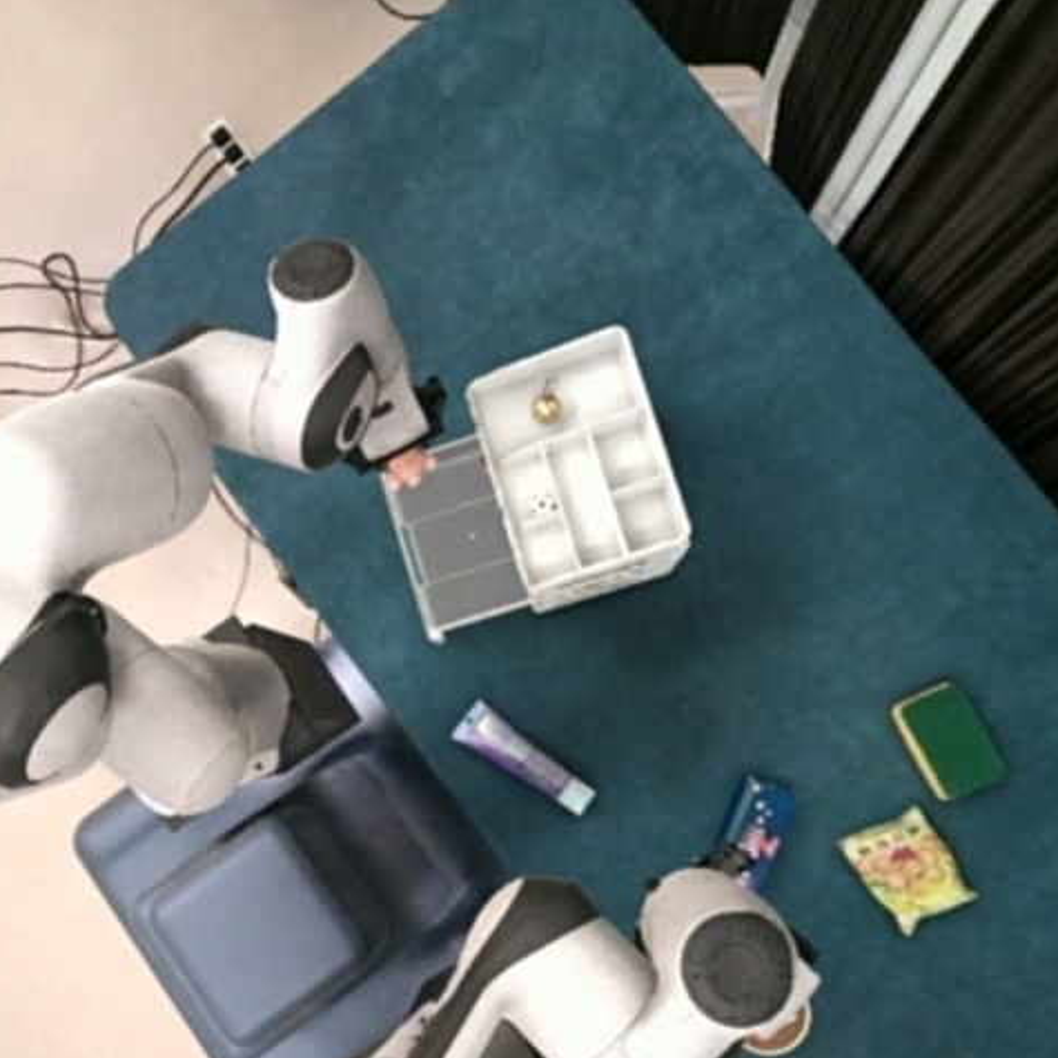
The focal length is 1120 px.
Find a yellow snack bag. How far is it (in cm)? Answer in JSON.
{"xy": [914, 885], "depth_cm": 116.9}
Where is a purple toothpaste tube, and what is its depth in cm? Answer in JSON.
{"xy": [506, 740], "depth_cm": 125.2}
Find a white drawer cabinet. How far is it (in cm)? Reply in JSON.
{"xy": [635, 488], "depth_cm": 104.3}
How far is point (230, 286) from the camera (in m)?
1.359
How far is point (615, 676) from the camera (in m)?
1.255
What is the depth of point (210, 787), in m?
0.931
